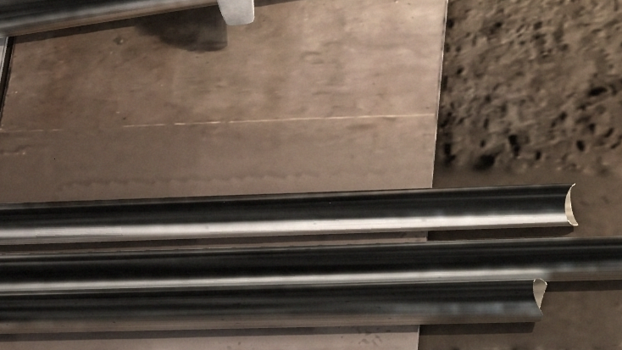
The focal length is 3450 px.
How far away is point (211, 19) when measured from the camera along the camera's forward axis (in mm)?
4569

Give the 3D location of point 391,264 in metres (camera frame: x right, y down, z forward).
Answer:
(0.099, 0.110, 4.225)

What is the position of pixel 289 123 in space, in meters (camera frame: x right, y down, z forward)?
(-0.028, -0.066, 4.443)

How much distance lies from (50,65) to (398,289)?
65.6cm

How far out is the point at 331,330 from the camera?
4245 millimetres

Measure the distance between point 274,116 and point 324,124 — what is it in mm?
68

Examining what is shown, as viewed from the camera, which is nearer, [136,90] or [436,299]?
[436,299]

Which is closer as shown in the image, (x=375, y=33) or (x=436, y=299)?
(x=436, y=299)

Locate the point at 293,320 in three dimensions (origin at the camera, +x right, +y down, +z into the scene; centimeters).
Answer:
(-2.1, 17.8, 422.5)

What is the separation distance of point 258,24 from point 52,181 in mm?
346

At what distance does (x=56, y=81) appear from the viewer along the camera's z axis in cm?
456.0

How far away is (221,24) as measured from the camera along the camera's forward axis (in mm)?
4561

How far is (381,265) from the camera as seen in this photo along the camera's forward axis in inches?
166.44

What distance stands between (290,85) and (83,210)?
0.329 m

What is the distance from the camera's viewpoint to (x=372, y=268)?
423.0cm

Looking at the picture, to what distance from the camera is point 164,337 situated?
428.8cm

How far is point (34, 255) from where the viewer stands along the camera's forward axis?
433.7cm

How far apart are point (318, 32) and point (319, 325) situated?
47.2cm

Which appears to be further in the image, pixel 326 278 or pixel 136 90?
pixel 136 90

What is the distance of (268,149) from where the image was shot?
442.6 centimetres

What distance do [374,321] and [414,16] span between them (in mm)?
490
